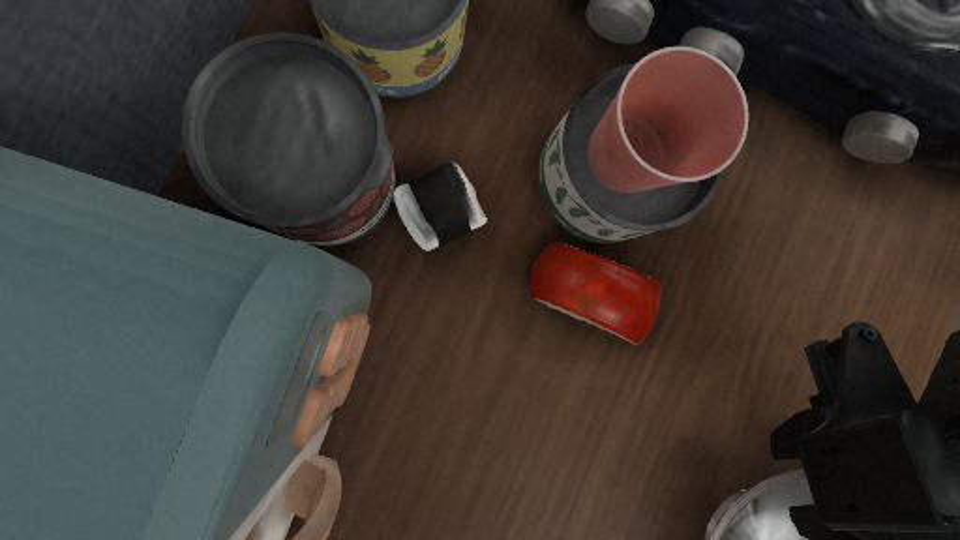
Would the pink tumbler at (642,130) make it through a 8 cm-wide passage?
Yes.

How far is the pink tumbler at (642,130) from me, looking through this camera, in cm? Tell me briefly.
The camera sees the pink tumbler at (642,130) at a depth of 22.3 cm.

